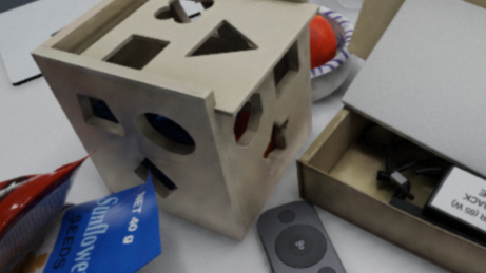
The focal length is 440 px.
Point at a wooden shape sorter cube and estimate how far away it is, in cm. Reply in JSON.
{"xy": [125, 37], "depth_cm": 31.2}
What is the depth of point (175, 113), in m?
0.261
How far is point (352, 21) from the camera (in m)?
0.540
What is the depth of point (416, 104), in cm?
34.2
